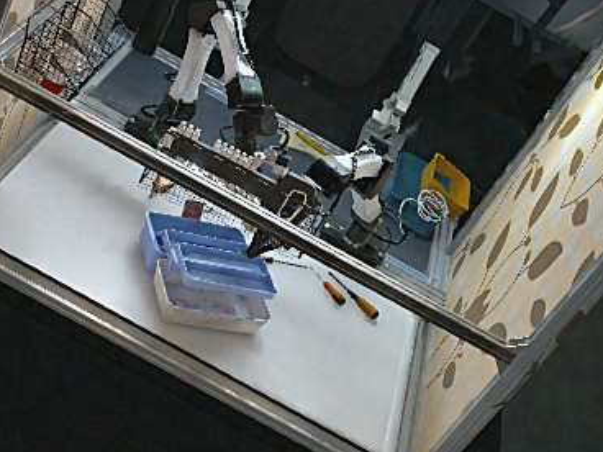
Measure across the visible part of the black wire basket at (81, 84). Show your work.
True span ≈ 18.4 cm
Edges: (39, 8), (96, 76)
Apparent span = √((96 - 39)² + (76 - 8)²) = 89 px
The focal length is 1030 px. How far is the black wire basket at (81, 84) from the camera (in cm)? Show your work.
Depth = focal length · true span / apparent span = 1030 · 18.4 / 89 = 212.9 cm
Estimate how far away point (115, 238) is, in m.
2.455
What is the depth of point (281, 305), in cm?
254.8
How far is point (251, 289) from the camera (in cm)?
231.0
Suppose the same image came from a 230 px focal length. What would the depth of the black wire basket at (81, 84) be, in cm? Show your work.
Depth = focal length · true span / apparent span = 230 · 18.4 / 89 = 47.6 cm
